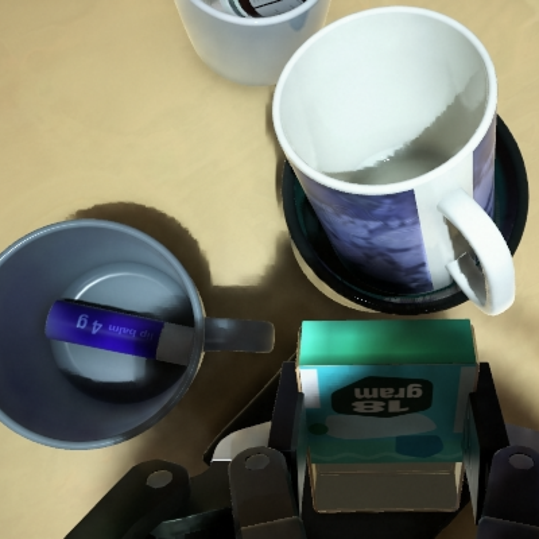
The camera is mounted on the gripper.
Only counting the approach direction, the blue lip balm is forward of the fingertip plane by 5.1 inches.
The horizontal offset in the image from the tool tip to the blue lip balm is 5.0 inches left.
